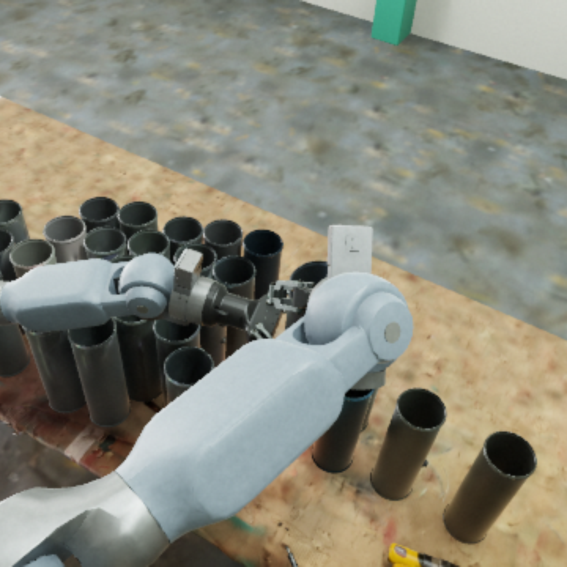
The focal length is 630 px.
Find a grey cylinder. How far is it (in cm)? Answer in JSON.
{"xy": [422, 422], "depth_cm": 118.7}
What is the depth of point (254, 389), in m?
0.492
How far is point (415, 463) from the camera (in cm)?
115.6
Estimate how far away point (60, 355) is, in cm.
121.2
